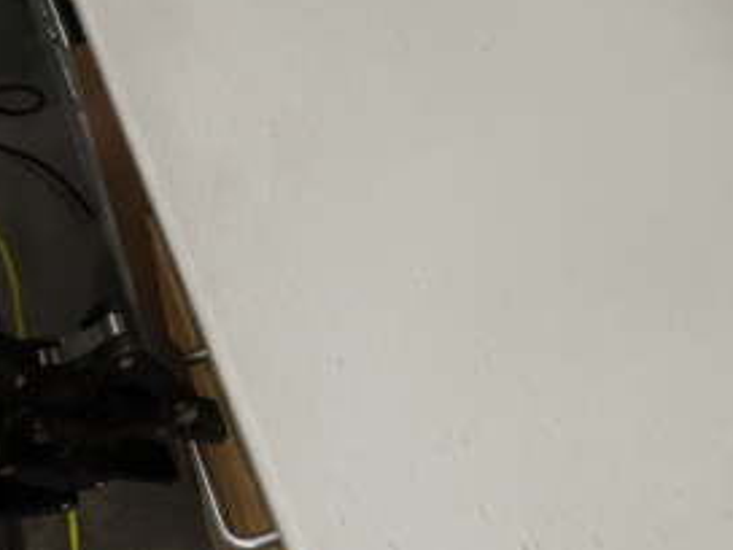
dist the drawer handle at pixel <219, 518> to pixel <1, 74> (inches)? A rough figure will do. Answer: 57
Depth of pixel <1, 74> from the viewer (inches)? A rough figure will do. Answer: 65
How much farther from the viewer is pixel <206, 413> than pixel <109, 432> (inches)? A rough figure will do. Answer: 2
Which is farther out, the drawer handle at pixel <219, 518> or pixel <71, 44>? Answer: pixel <71, 44>
